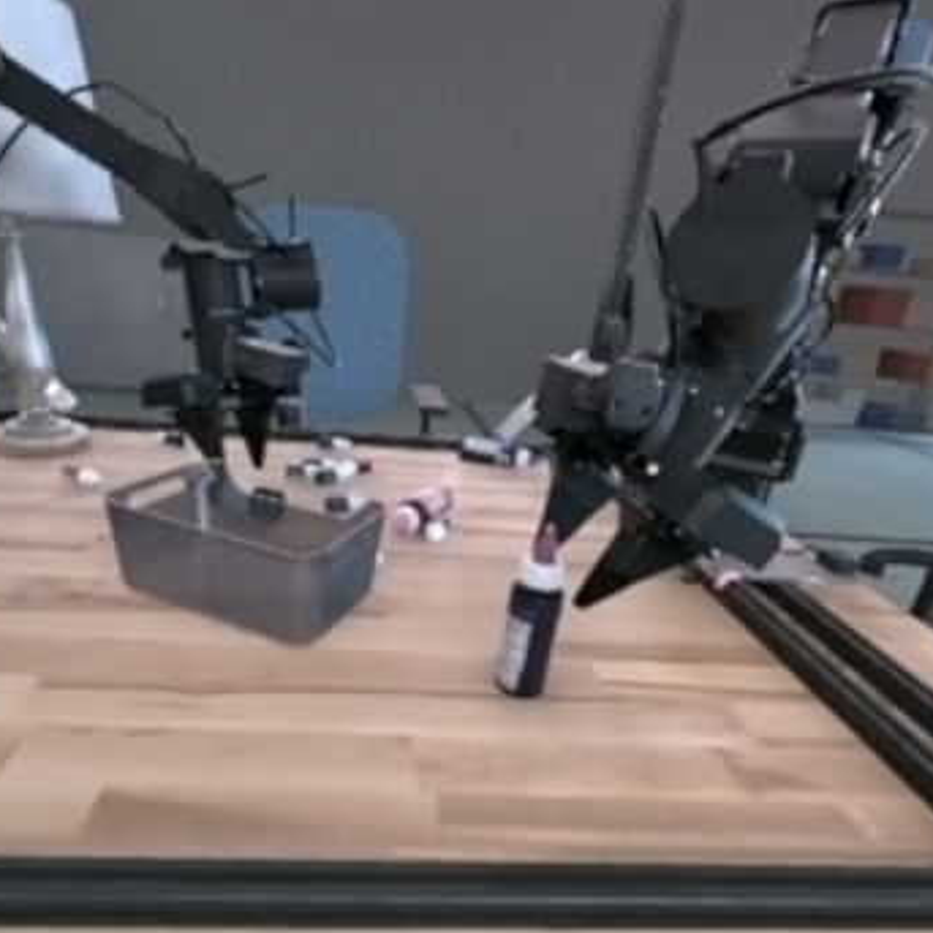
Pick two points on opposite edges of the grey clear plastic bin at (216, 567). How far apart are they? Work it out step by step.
Real span ≈ 20.7 cm
Opposite edges: (106, 518), (372, 582)
Span in pixels = √((372 − 106)² + (582 − 518)²) = 274 px
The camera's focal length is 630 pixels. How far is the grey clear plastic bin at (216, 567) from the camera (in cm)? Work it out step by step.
Distance from the camera = focal length × real span / span in pixels = 630 × 20.7 / 274 = 47.6 cm
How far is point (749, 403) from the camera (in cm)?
34.4
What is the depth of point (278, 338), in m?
1.75
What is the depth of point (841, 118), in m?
0.33
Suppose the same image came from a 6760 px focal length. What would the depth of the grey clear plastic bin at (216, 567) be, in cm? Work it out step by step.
Distance from the camera = focal length × real span / span in pixels = 6760 × 20.7 / 274 = 510.7 cm
